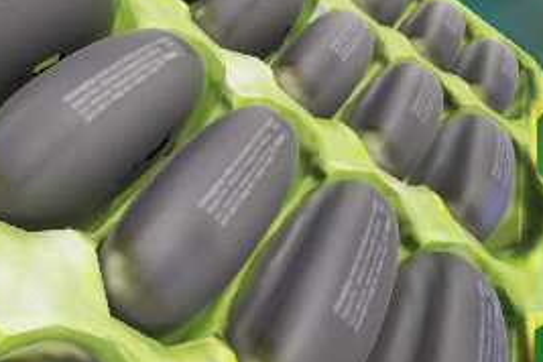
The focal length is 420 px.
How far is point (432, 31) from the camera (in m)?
0.17
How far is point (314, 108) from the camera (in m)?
0.12
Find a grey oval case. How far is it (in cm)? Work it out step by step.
Position in the image: (72, 129)
Edge pixels: (33, 79), (133, 183)
Span in pixels = √((133 - 33)² + (183 - 79)²) = 144 px
Real span ≈ 2.8 cm
Depth = focal length · real span / span in pixels = 420 · 2.8 / 144 = 8.2 cm
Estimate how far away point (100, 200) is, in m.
0.09
